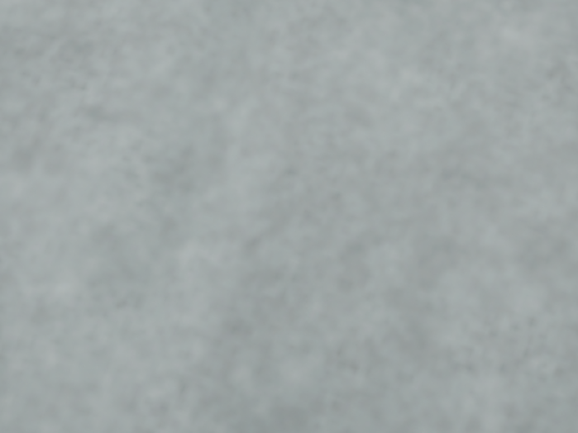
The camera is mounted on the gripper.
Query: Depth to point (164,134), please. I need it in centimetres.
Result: 19.4
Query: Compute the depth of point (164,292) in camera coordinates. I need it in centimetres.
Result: 19.0
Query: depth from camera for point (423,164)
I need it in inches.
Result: 7.5
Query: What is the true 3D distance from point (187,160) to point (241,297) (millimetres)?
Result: 25
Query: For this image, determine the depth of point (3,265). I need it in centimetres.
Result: 19.3
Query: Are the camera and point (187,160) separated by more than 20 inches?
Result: no
